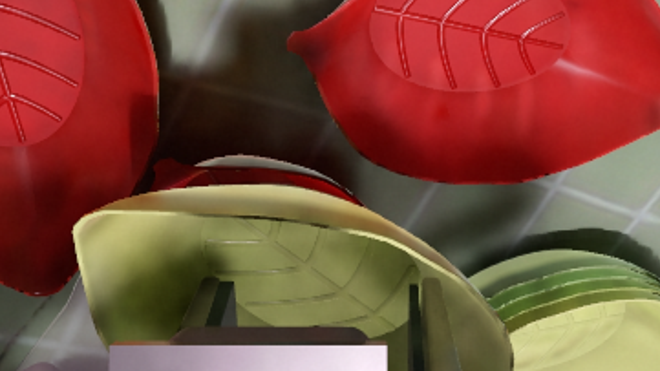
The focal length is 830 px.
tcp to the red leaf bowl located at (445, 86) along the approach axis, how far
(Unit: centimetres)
The red leaf bowl located at (445, 86): 6.5 cm.
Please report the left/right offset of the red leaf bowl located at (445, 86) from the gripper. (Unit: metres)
Looks like 0.031 m right.
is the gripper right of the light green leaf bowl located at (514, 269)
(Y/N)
N
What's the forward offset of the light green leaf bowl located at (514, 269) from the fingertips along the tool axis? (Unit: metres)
About 0.076 m, forward only.
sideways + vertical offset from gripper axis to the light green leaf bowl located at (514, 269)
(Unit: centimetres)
You'd move 5.5 cm right and 3.3 cm down.
